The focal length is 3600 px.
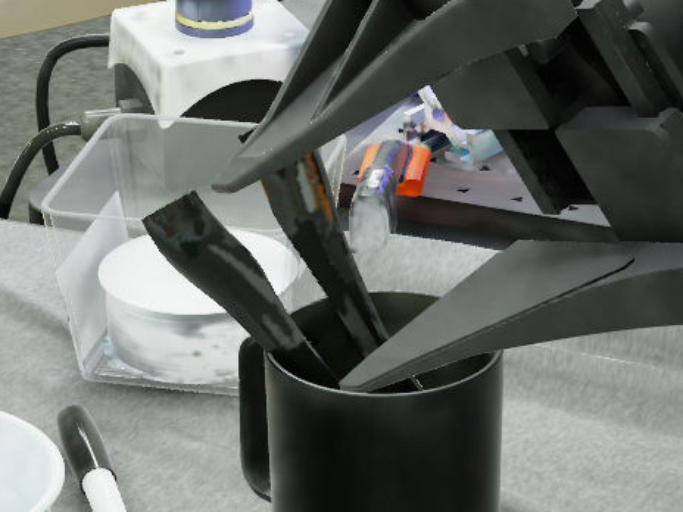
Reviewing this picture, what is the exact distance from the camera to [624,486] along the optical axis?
4.444ft

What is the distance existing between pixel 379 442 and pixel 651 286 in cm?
19.3

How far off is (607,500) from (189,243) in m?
0.228

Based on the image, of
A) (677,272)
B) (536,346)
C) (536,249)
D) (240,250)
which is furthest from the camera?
(536,346)

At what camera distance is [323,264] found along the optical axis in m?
1.262

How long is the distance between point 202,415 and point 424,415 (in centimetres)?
22.8

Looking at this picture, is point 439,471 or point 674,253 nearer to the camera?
point 674,253

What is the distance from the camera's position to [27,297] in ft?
4.938

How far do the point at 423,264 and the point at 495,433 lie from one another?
27.3 cm

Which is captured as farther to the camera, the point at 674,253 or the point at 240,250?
the point at 240,250

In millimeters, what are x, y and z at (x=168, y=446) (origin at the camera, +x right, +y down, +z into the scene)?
(-67, 74, 1391)

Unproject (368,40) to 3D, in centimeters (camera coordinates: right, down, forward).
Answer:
(0.8, -6.3, 104.9)

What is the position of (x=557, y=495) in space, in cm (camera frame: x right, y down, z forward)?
(8.1, 8.9, 134.8)

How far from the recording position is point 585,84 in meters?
1.052

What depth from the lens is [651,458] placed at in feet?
4.505

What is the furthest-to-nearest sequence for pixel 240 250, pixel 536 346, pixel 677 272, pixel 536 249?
pixel 536 346
pixel 240 250
pixel 536 249
pixel 677 272

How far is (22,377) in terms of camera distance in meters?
1.447

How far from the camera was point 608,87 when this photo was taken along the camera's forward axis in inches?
41.10

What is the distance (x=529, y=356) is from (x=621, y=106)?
409 millimetres

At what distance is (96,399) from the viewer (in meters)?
1.428

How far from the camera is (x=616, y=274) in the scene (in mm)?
1044

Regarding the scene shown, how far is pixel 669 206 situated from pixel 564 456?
0.355 metres

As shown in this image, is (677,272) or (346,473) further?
(346,473)
